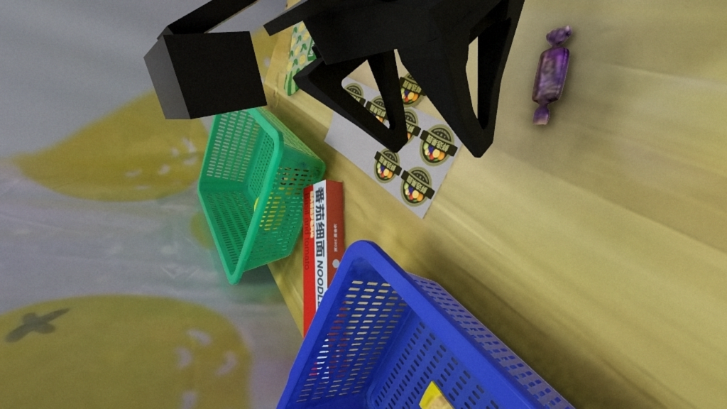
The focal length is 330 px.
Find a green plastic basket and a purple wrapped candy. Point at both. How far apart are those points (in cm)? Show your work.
Green plastic basket: pixel (262, 176), depth ≈ 73.2 cm
Purple wrapped candy: pixel (546, 89), depth ≈ 27.3 cm
Difference across the image ≈ 38.2 cm
Depth difference = 73.2 − 27.3 = 45.9 cm
Distance = √(difference across the image² + depth difference²) = √(38.2² + 45.9²) = 59.7 cm
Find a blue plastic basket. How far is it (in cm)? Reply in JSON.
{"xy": [414, 356], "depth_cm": 36.0}
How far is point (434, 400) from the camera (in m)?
0.33
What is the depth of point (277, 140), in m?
0.44
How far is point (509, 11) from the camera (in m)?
0.13
